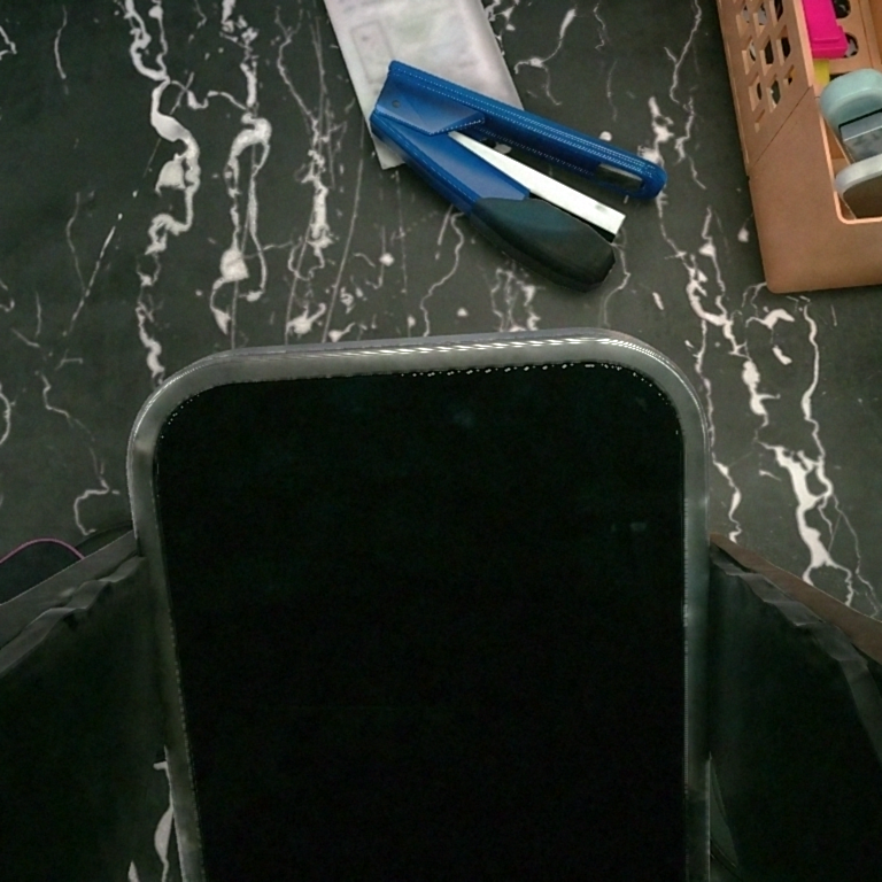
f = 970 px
Looking down from my wrist, is the orange divided rack at (783, 208) off to my left? Answer yes or no.
No
How far away is the blue stapler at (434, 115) from the hand's fingertips? Report lengths in centimeters. Answer in a sentence.
The straight-line distance between the gripper tips and the blue stapler is 39.1cm.
How far is the orange divided rack at (783, 208) in front of your fingers, counting only the direction they point? Report lengths in centimeters. Answer in a sentence.
In the pointing direction, the distance still to close between the jaws and the orange divided rack at (783, 208) is 30.9cm.
